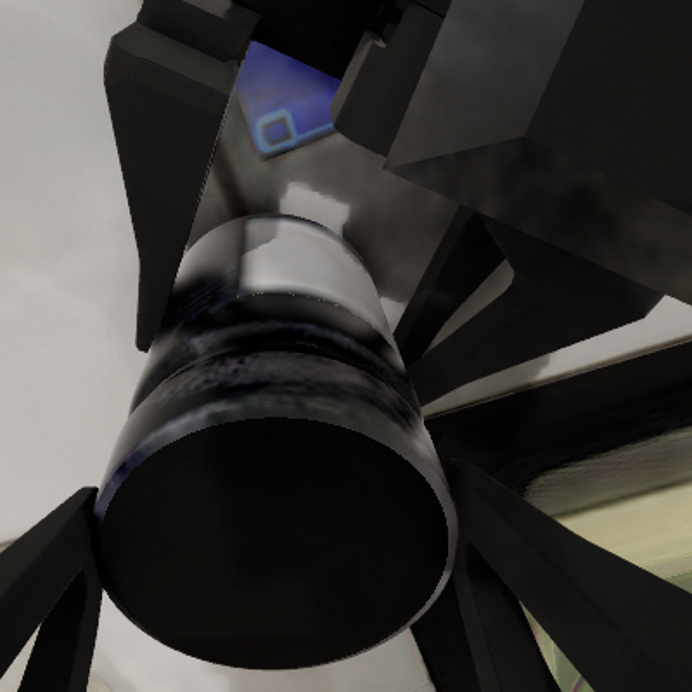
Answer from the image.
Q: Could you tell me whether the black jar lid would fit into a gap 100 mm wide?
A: yes
